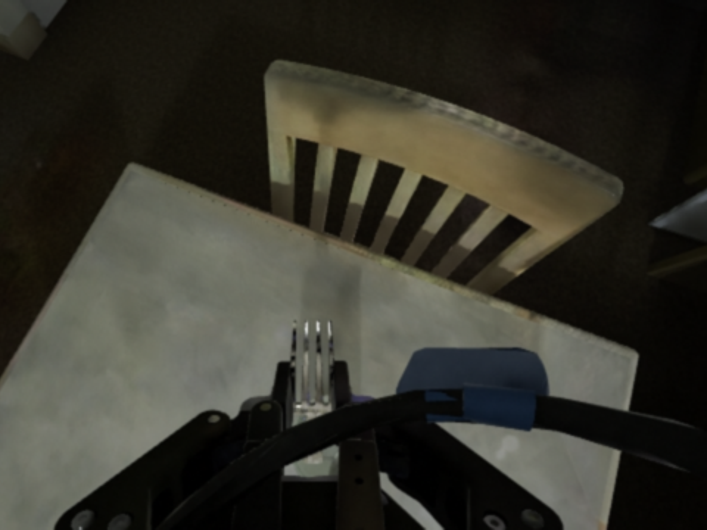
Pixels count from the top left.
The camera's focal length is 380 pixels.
<question>How far is the fork at (x=308, y=410) from me, looking through this camera, in cm? Roughly is fine. Answer in a sentence.</question>
<answer>The depth of the fork at (x=308, y=410) is 19 cm.</answer>
<question>Which is the more distant of the spot at (x=688, y=97) and the wooden chair at (x=579, y=200)? Answer in a sentence.</question>
<answer>Ranking the spot at (x=688, y=97) and the wooden chair at (x=579, y=200) by depth, the farther comes out as the spot at (x=688, y=97).</answer>
<question>Is it more than 26 cm from the camera to the spot at (x=414, y=442)?</question>
<answer>no</answer>
<question>How far does the camera sit from the spot at (x=339, y=230), in cm? Roughly is fine. Answer in a sentence.</question>
<answer>Relative to the camera, the spot at (x=339, y=230) sits at a depth of 134 cm.</answer>
<question>The spot at (x=582, y=376) further away than the spot at (x=268, y=33)?</question>
<answer>no</answer>
<question>Please estimate how far the spot at (x=268, y=33) lies from the fork at (x=308, y=410). I need it in cm. Roughly is fine. Answer in a sentence.</question>
<answer>The segment joining the spot at (x=268, y=33) and the fork at (x=308, y=410) has a length of 173 cm.</answer>
